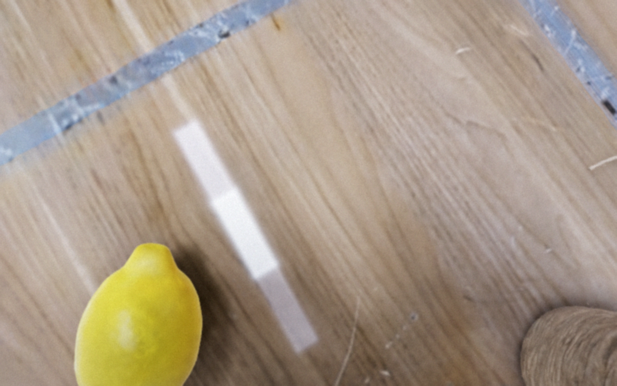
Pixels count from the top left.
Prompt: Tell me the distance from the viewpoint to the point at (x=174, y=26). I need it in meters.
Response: Approximately 0.224 m

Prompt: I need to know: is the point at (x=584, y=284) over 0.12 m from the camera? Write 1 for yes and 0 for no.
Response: 1

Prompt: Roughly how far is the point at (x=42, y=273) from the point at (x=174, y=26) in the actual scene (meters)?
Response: Approximately 0.182 m

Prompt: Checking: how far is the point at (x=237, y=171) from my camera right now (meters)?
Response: Approximately 0.214 m

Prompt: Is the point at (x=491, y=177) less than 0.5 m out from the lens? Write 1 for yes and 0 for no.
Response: 1

